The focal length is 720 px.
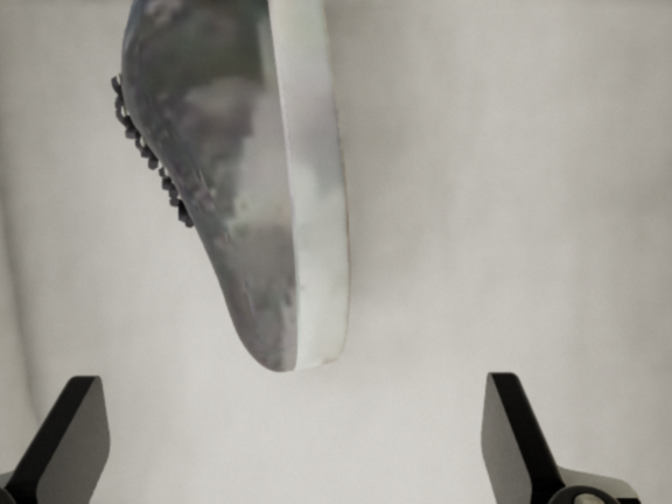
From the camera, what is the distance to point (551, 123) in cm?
31.2

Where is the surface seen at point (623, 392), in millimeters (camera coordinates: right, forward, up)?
(132, 331, -65)

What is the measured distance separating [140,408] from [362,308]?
113mm

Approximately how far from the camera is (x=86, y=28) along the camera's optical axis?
1.001 ft

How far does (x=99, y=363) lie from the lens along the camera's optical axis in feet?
1.075

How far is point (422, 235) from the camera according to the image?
31.9 cm

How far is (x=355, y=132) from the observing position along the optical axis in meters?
0.312

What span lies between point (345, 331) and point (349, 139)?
10.0cm

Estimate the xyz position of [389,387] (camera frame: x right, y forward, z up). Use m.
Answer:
(0.024, 0.330, -0.062)

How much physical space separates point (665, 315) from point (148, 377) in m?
0.237

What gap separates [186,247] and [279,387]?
7.7 centimetres

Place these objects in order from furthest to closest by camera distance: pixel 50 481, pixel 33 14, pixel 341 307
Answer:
pixel 33 14 → pixel 341 307 → pixel 50 481

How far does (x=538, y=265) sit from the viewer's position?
32.1 cm

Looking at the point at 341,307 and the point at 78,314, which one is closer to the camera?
the point at 341,307

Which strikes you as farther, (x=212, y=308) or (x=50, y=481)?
(x=212, y=308)

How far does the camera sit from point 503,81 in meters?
0.309

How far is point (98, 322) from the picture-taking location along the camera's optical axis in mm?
325
